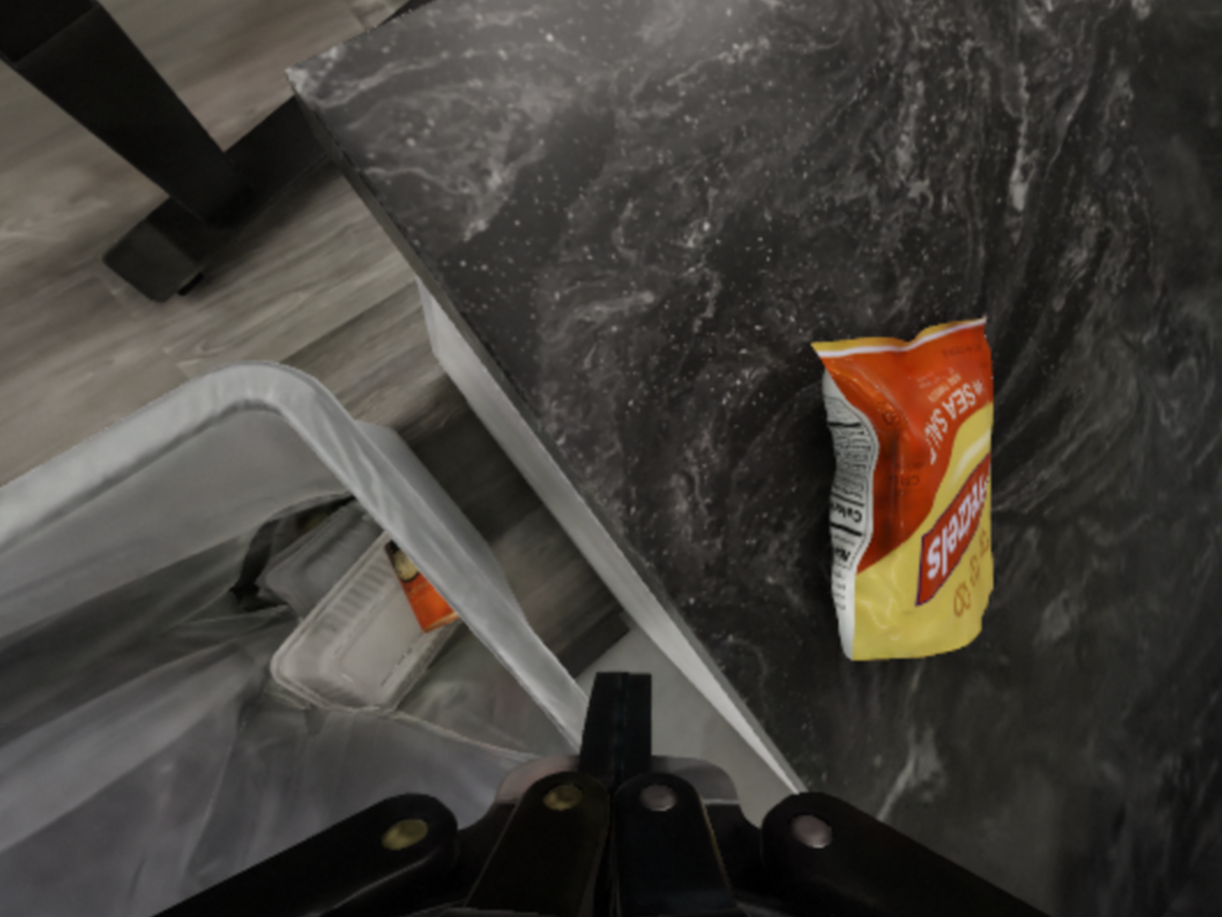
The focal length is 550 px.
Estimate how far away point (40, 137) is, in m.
0.784
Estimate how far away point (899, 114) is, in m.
0.239
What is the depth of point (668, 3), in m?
0.201
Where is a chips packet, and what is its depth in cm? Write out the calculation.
Position in the image: (902, 583)
Edges: (900, 339), (926, 655)
Size in pixels = sqrt((926 - 900)^2 + (655 - 339)^2) = 317 px
Real size: about 12.7 cm
Distance from the camera = focal length * real size / size in pixels = 550 * 12.7 / 317 = 22.0 cm
